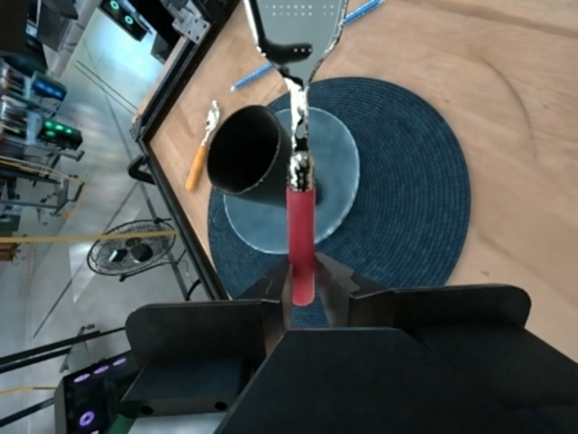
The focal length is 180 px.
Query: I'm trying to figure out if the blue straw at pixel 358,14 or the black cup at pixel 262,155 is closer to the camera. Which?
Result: The black cup.
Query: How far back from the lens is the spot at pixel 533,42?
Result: 181 millimetres.
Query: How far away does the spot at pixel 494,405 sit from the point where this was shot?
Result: 17 millimetres.
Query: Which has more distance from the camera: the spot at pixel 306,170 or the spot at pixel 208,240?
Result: The spot at pixel 208,240.
